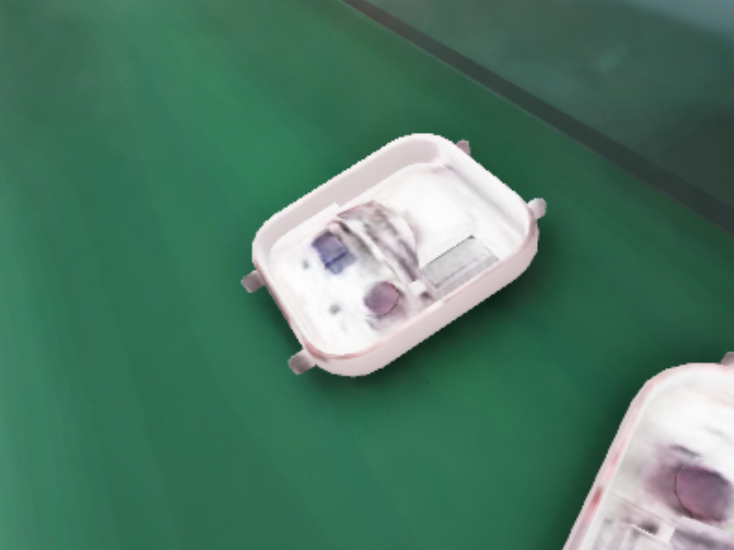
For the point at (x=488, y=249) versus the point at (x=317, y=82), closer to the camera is the point at (x=488, y=249).
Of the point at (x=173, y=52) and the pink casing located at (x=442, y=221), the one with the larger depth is the point at (x=173, y=52).
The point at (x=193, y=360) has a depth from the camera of 0.103 meters.
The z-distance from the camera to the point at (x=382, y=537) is 0.076 meters.
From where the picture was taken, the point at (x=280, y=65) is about 0.157 meters away.
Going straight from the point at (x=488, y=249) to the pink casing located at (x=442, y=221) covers 0.013 meters.
